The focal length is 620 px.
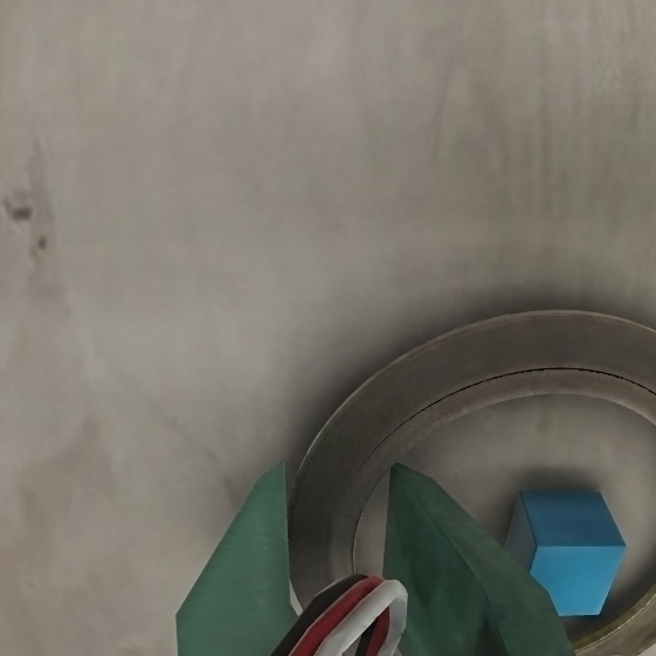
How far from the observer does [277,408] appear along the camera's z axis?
12.5cm

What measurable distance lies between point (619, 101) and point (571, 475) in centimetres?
7.7

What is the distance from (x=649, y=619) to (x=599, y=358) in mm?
74

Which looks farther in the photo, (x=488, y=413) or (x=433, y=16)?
(x=488, y=413)

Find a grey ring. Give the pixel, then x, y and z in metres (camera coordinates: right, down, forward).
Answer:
[326, 513], at (0.000, 0.037, 0.120)

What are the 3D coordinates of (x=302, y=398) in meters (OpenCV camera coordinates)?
(-0.005, 0.014, 0.123)

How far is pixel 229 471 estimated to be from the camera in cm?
13.1

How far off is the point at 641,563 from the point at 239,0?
15.2 cm

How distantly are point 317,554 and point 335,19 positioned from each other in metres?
0.104

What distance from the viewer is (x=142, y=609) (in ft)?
0.489

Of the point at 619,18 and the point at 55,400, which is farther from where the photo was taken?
the point at 55,400

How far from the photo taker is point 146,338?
0.122m

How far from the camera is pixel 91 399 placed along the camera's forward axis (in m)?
0.128

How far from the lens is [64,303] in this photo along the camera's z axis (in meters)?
0.121

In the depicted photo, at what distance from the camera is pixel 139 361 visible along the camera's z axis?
12.4cm

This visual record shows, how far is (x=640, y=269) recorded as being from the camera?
10.9 centimetres

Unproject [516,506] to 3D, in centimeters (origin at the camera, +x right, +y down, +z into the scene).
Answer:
(4.1, 3.9, 12.6)
